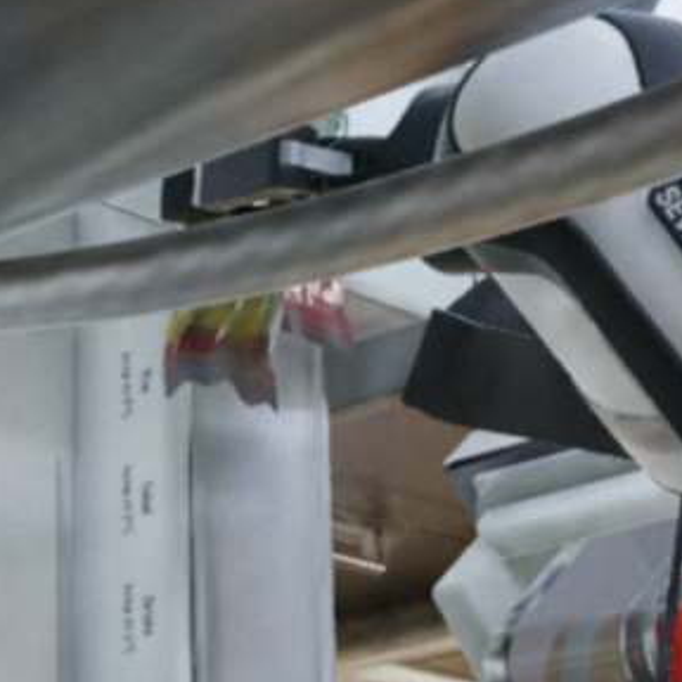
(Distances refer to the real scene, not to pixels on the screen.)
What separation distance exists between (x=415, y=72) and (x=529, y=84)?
5.8 cm

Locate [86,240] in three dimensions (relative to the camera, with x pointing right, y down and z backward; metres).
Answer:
(-0.131, -0.052, -1.504)

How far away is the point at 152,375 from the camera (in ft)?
4.782

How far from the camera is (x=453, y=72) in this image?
146.7 centimetres

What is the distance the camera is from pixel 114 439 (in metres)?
1.461

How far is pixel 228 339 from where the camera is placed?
1199mm

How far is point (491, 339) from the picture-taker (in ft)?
3.464

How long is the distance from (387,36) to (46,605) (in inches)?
25.06

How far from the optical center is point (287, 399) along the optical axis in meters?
1.471

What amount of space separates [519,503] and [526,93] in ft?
1.603

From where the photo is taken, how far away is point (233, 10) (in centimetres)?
83.2

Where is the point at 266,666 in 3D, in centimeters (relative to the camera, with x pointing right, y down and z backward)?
(-3.6, 15.7, -141.8)

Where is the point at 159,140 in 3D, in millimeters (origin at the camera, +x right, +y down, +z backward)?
(-57, -63, -916)

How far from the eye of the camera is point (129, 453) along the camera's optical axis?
1.453m

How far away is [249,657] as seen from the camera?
1415 millimetres
